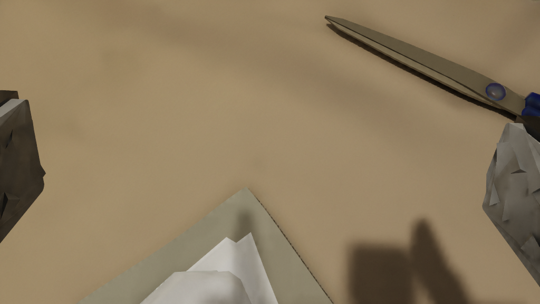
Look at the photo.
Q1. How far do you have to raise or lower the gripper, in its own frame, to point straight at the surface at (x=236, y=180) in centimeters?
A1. 8.6 cm down

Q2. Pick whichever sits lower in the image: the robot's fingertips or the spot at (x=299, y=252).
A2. the spot at (x=299, y=252)

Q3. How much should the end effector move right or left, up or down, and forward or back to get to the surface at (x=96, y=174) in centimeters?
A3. 8.5 cm to the left / 8.3 cm down / 14.3 cm forward

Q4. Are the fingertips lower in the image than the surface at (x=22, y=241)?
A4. no

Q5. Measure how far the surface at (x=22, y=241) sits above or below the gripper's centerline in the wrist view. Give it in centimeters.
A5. 10.5 cm down

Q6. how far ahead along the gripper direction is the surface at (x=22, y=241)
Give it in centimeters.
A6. 11.7 cm

